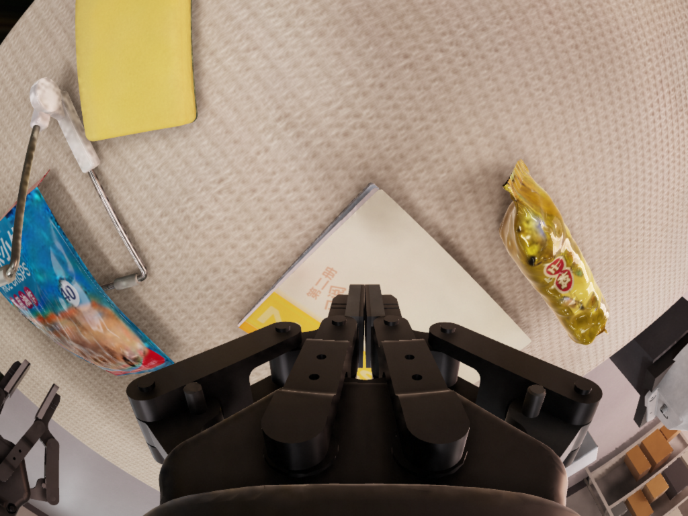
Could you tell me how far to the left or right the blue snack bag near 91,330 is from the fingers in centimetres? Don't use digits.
left by twenty-one centimetres
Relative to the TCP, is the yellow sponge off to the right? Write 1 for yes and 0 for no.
0
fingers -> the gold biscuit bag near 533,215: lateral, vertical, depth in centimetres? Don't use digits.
right by ten centimetres, up by four centimetres and forward by four centimetres
